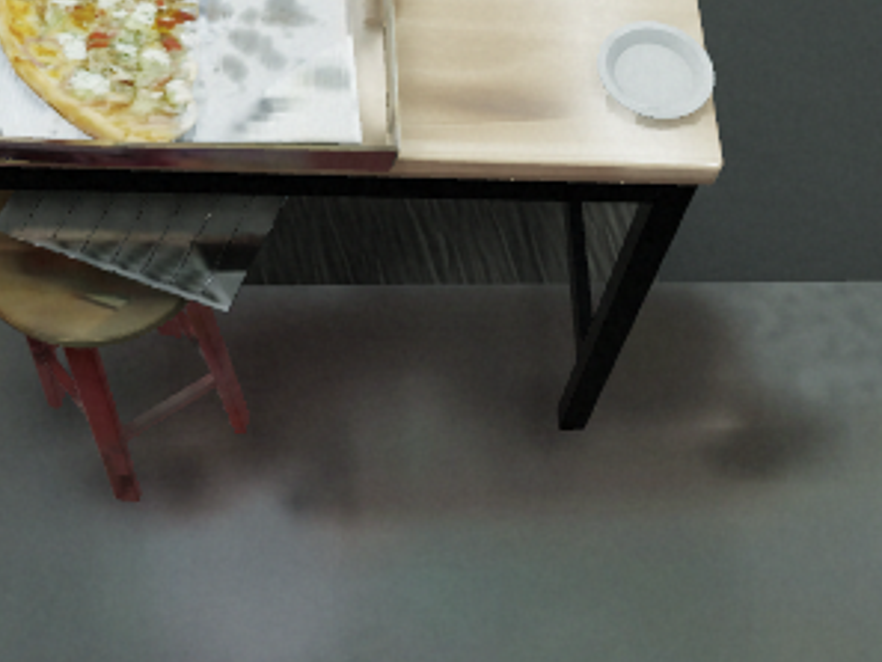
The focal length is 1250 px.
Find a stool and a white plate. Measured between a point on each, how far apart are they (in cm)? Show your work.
Stool: pixel (69, 310), depth ~ 167.1 cm
White plate: pixel (654, 81), depth ~ 162.2 cm
Difference in the image plane ~ 83.2 cm
Depth difference = 167.1 - 162.2 = 4.9 cm
Distance = sqrt(difference in the image plane**2 + depth difference**2) = sqrt(83.2**2 + 4.9**2) = 83.3 cm
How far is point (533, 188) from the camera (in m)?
1.62
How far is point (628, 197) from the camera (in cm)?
165.8
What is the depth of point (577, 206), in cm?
235.6
